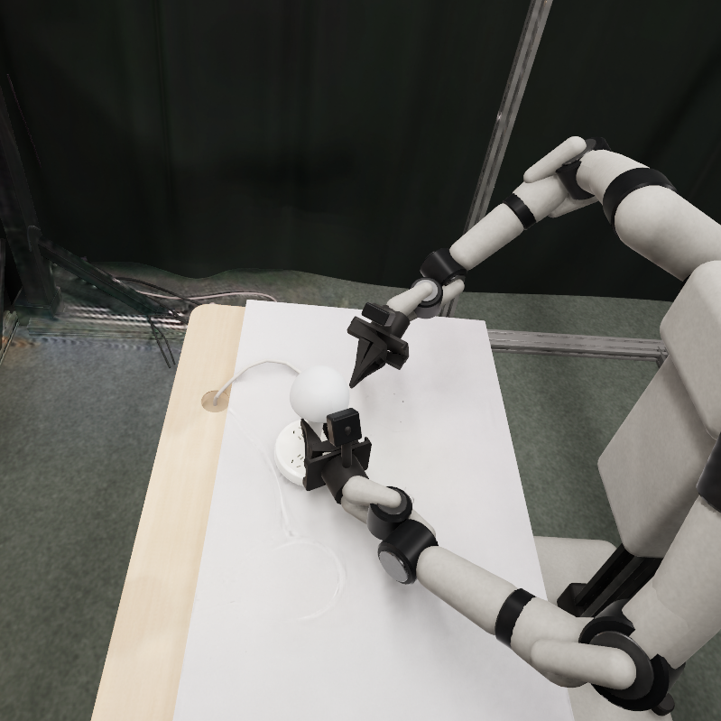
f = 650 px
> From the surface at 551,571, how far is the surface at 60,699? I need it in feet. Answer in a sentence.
The estimated distance from the surface at 60,699 to the surface at 551,571 is 3.5 feet.
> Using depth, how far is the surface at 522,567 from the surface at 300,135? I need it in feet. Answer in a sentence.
The vector from the surface at 522,567 to the surface at 300,135 has a length of 4.8 feet.
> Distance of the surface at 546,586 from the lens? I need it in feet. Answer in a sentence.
The z-distance from the camera to the surface at 546,586 is 4.7 feet.
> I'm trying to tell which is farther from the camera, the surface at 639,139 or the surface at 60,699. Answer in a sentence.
Of the surface at 639,139 and the surface at 60,699, the camera is farther from the surface at 639,139.
